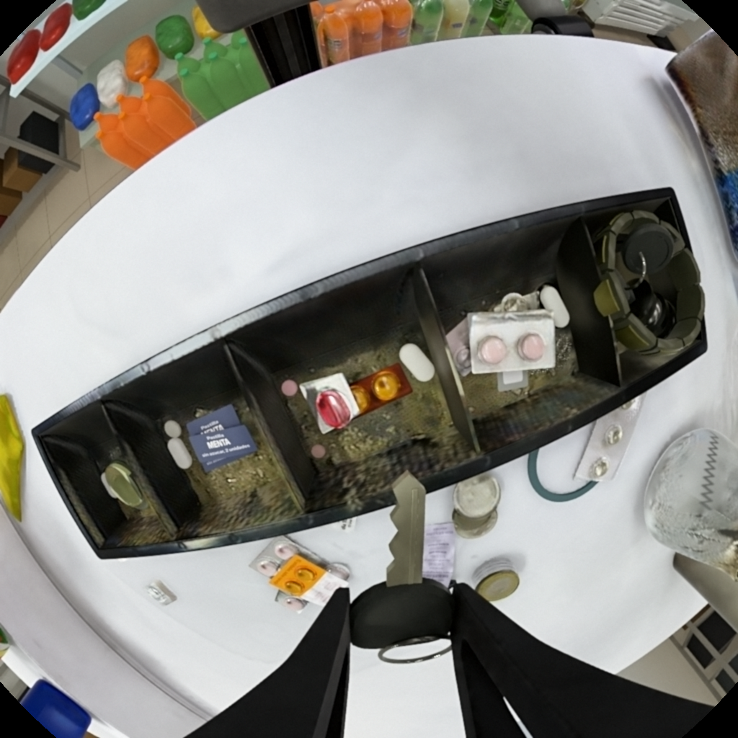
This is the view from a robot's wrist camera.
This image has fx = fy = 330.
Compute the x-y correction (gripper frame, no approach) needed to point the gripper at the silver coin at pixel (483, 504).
4.6 cm right; 1.5 cm down
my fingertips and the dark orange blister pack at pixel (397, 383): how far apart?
approximately 8.4 cm
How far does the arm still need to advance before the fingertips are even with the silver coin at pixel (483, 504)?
approximately 7.0 cm
